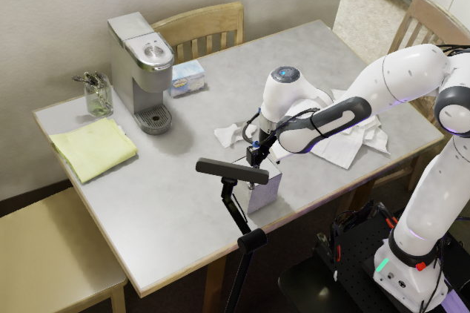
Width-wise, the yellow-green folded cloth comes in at 0.20 m.
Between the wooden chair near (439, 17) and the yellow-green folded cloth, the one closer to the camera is the yellow-green folded cloth.
